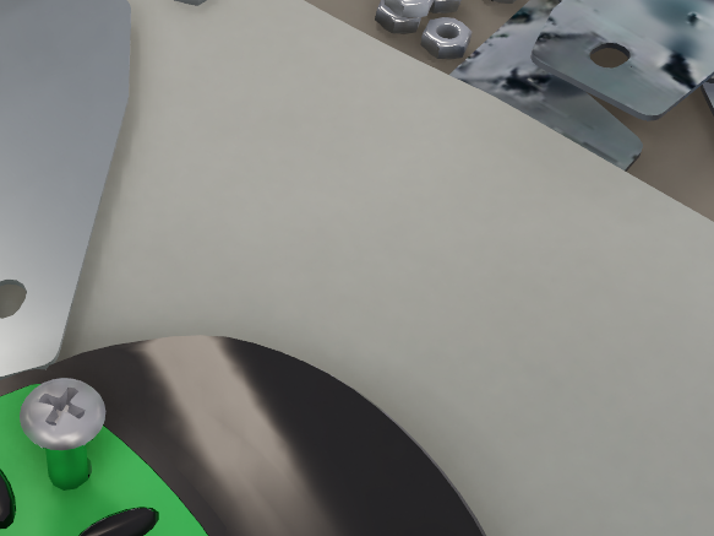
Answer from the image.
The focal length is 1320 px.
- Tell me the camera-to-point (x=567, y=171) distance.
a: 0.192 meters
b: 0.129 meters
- a
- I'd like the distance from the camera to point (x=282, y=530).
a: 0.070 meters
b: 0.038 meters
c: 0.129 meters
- c
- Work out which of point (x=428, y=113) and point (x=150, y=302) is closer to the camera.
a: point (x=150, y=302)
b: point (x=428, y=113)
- a
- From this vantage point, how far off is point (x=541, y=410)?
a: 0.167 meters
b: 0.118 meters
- a
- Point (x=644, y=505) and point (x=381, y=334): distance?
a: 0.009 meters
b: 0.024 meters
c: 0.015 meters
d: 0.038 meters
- d
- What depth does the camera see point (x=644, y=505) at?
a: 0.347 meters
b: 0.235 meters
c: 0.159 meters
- c
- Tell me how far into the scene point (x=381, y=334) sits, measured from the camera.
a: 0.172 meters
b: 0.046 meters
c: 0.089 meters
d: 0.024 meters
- a
